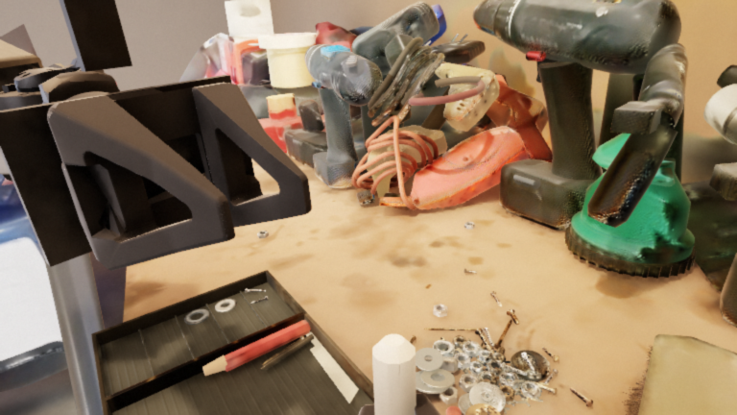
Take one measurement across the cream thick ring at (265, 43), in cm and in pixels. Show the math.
Real size ≈ 11.1 cm
Edges: (259, 42), (315, 39)
Size in pixels = √((315 - 259)² + (42 - 39)²) = 56 px
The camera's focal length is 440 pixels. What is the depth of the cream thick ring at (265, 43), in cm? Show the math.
Distance = focal length · real size / size in pixels = 440 · 11.1 / 56 = 87.2 cm
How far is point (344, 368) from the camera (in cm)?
31.7
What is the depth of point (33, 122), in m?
0.172
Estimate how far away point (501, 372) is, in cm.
30.9
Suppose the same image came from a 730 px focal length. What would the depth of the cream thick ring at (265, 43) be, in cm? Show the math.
Distance = focal length · real size / size in pixels = 730 · 11.1 / 56 = 144.7 cm
